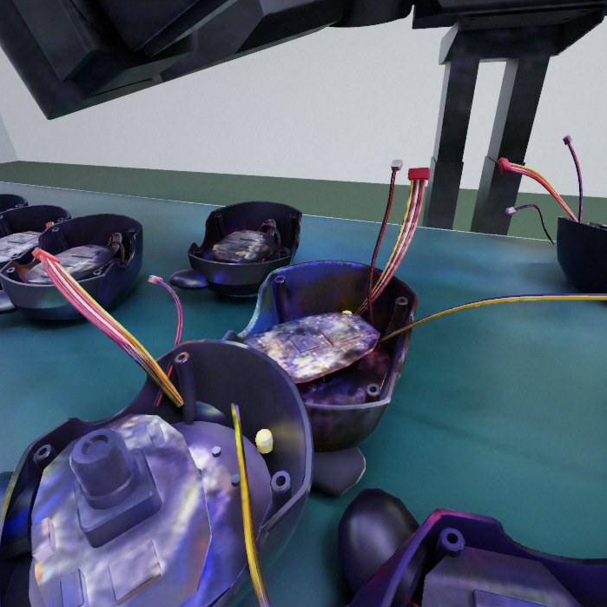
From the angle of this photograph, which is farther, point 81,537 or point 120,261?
point 120,261

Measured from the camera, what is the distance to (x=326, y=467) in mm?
127

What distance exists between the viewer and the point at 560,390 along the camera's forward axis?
0.171 meters

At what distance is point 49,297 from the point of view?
0.221 meters

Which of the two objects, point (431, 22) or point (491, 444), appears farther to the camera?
point (431, 22)

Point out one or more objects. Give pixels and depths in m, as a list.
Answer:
- thin red wire [393, 166]: 0.170 m
- black housing [254, 227]: 0.308 m
- circuit board [106, 569]: 0.086 m

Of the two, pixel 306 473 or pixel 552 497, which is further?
pixel 552 497

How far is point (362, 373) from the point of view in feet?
0.526

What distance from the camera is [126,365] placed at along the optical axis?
199mm

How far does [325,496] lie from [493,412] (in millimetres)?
86

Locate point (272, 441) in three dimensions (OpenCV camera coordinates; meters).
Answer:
(-0.011, 0.048, 0.125)

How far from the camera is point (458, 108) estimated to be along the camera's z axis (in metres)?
0.555

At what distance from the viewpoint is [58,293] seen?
22.2 cm

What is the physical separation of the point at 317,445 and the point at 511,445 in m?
0.083

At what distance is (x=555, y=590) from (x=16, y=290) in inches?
11.36

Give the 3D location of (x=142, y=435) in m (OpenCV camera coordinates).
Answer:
(-0.053, 0.044, 0.119)

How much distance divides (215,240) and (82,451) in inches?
8.91

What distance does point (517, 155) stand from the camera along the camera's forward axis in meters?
0.569
